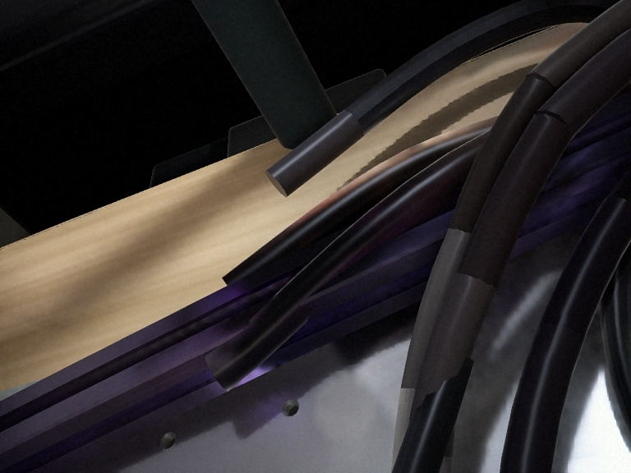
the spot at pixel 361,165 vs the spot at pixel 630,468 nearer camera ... The spot at pixel 630,468
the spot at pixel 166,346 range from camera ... 19.4 cm
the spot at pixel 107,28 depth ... 96.9 cm
